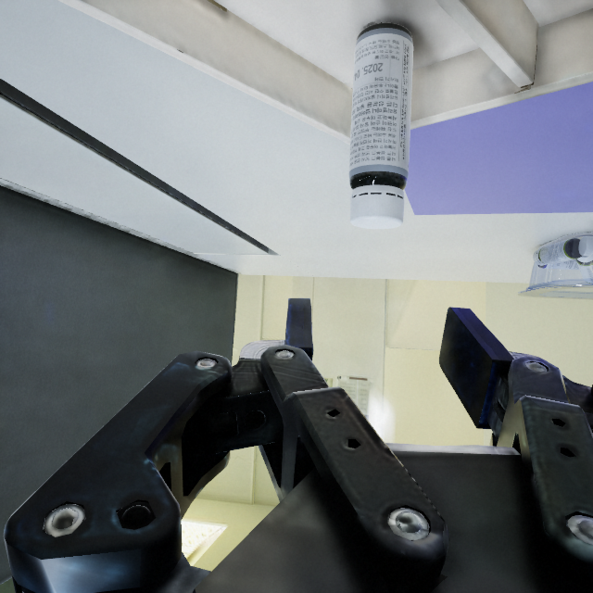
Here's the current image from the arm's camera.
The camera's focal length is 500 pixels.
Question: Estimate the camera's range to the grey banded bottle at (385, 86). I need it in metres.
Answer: It's 0.193 m away.

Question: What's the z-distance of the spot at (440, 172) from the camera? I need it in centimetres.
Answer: I'd estimate 37.6 cm.

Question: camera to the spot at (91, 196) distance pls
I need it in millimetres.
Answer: 520 mm, roughly.

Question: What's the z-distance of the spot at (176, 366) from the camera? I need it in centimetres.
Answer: The camera is 11.3 cm from the spot at (176, 366).

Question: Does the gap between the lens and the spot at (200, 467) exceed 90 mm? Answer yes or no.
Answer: Yes

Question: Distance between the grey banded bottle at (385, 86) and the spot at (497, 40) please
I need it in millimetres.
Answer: Looks like 42 mm.

